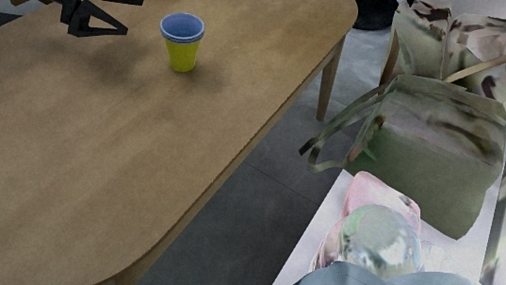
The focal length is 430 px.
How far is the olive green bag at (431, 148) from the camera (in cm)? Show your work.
Physical span ≈ 26.1 cm
Edges: (344, 108), (496, 179)
Span in pixels = √((496 − 344)² + (179 − 108)²) = 168 px
Distance from the camera = focal length × physical span ÷ span in pixels = 430 × 26.1 ÷ 168 = 66.8 cm
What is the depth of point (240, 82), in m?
0.80
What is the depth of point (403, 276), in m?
0.45
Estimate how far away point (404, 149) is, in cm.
63.8
